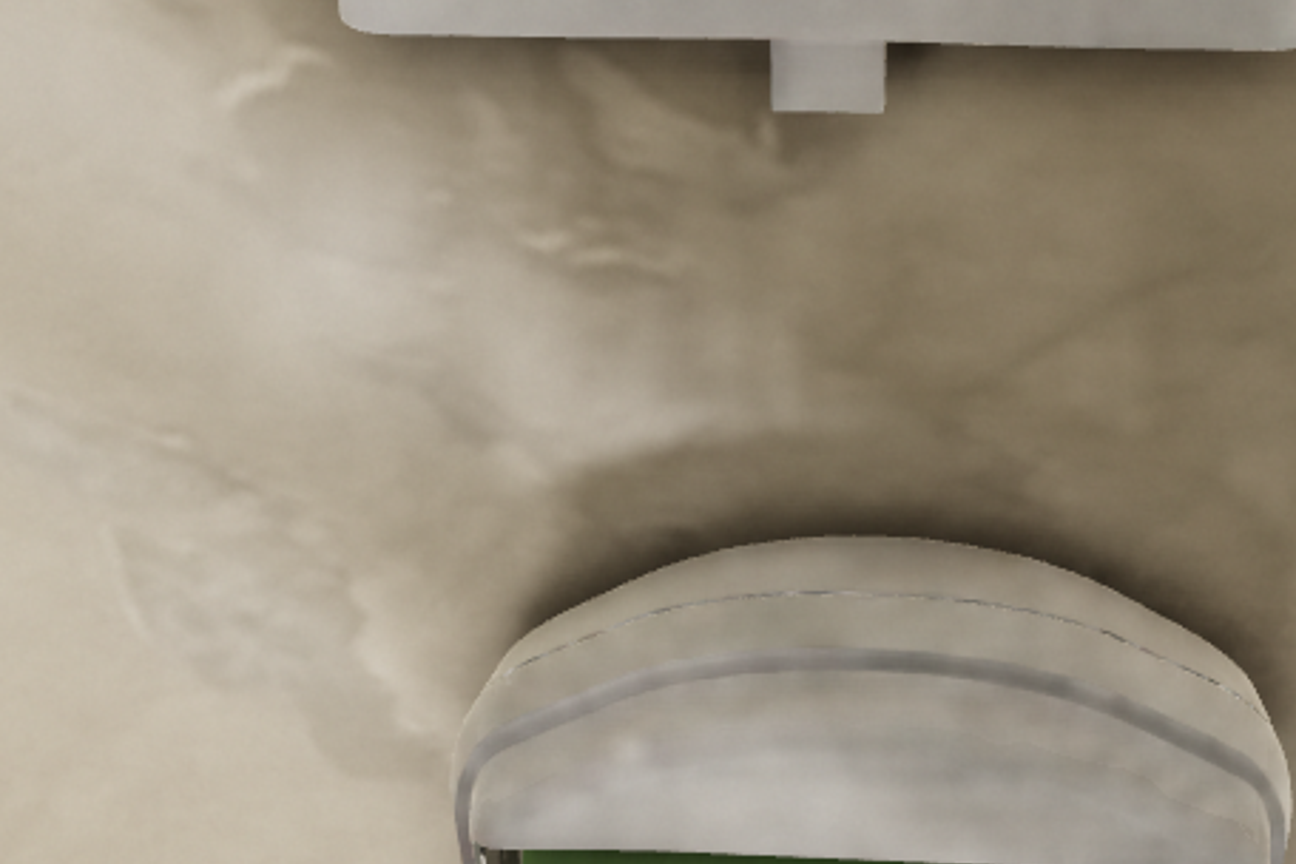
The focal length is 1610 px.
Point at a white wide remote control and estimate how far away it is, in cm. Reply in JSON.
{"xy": [925, 729], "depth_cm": 9.2}
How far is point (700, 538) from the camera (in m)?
0.106
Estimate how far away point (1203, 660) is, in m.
0.101
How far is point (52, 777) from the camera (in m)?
0.119
